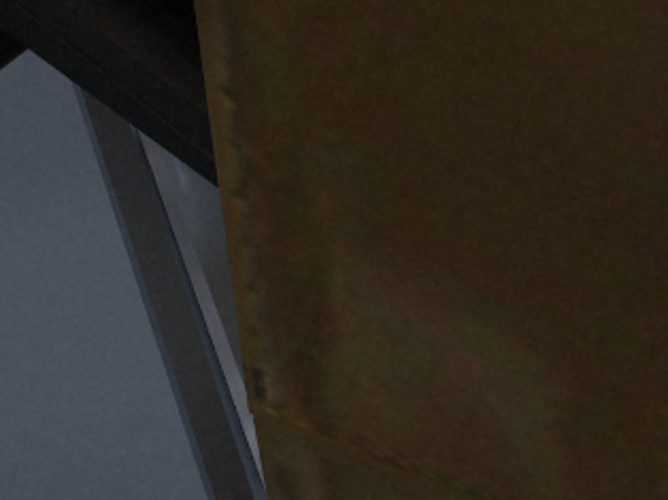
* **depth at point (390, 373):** 0.251 m
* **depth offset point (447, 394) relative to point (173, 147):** -0.038 m
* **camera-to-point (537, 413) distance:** 0.244 m
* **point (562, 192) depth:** 0.211 m
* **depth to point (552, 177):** 0.210 m
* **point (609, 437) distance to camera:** 0.241 m
